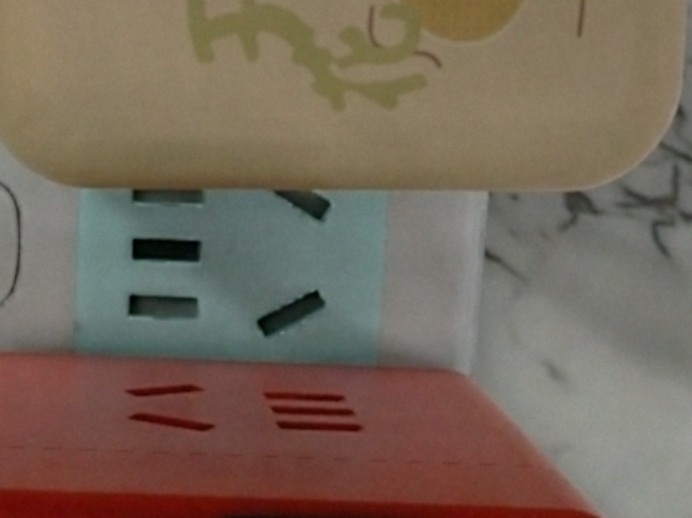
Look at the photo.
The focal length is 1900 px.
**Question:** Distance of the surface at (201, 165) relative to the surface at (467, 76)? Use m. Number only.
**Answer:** 0.022

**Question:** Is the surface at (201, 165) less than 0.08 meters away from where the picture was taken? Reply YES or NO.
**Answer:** NO

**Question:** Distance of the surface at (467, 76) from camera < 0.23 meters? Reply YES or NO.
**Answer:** YES

